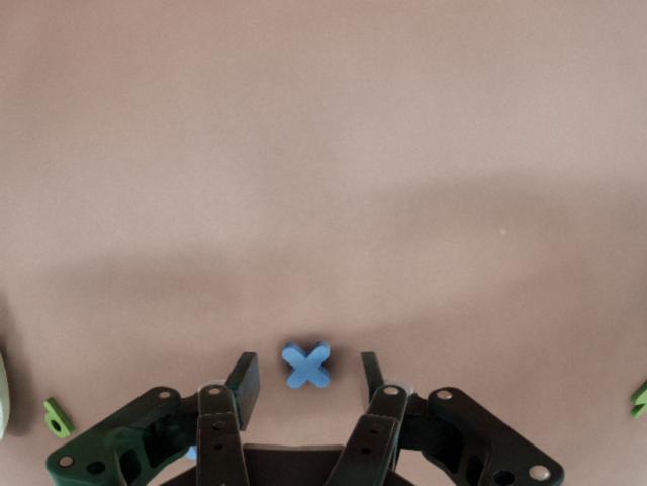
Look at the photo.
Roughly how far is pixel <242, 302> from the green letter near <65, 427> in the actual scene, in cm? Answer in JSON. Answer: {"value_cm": 19.1}
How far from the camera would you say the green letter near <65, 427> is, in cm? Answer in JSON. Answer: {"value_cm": 17.6}
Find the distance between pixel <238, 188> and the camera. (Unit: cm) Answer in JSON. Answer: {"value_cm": 16.4}
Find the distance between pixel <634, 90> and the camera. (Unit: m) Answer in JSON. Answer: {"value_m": 0.154}
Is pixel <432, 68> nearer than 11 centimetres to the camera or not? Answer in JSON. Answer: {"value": false}
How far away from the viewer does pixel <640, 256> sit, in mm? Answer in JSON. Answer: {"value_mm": 168}
